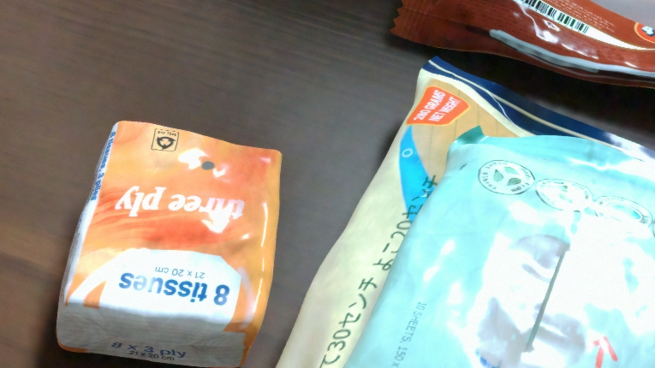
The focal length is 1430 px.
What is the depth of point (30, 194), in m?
0.44
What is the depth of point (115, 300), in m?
0.38
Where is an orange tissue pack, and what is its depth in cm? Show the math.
Location: (187, 234)
Endpoints: (75, 230), (273, 270)
Size in the image = √((273 − 75)² + (270 − 230)²) = 202 px
Real size ≈ 5.6 cm
Distance from the camera = focal length × real size ÷ size in the image = 1430 × 5.6 ÷ 202 = 39.6 cm
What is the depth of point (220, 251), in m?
0.40
